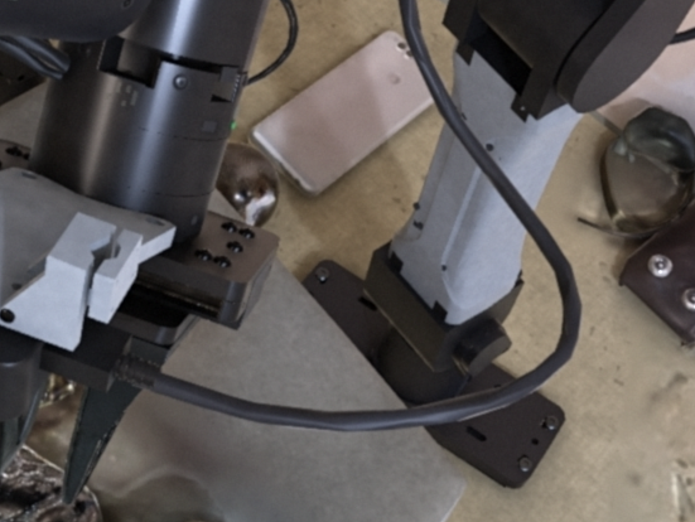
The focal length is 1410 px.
### Checking: how far is the pale pink phone near (293, 141) from the point at (165, 399), in cm? Roughly is fine.
Approx. 44 centimetres

### what is distance of the pale pink phone near (293, 141) to the camera
Use cm. Roughly is fine.
Approx. 103 centimetres

### Does the point at (165, 399) appear closer to the camera than the point at (80, 193) in this picture?
Nope

